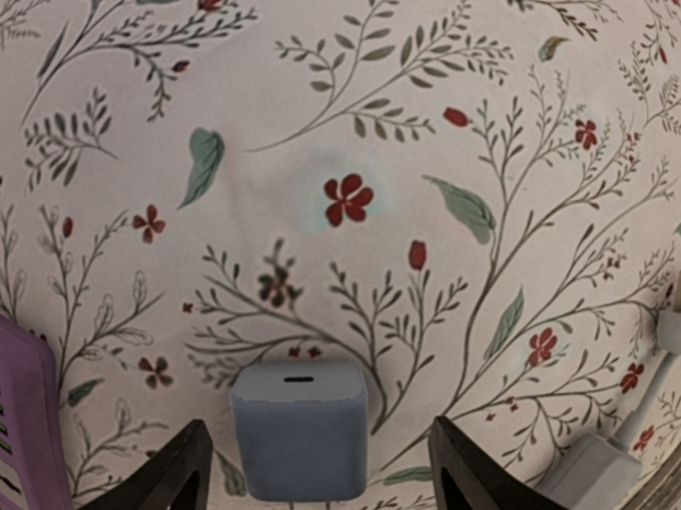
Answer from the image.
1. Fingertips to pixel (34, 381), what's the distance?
11.1 centimeters.
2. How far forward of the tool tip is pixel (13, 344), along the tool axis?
1.1 centimeters.
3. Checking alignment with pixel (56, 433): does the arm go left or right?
Left.
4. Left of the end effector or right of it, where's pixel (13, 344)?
Left.
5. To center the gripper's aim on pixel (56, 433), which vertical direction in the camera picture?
Down.
